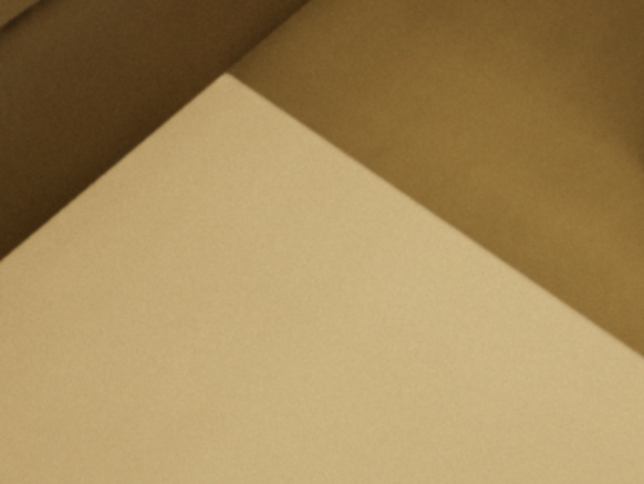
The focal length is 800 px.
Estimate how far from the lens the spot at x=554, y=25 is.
364 mm
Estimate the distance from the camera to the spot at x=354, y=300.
222 mm
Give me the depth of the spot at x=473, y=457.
199 mm
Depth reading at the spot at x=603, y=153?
328 mm
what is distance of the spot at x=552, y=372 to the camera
209 mm
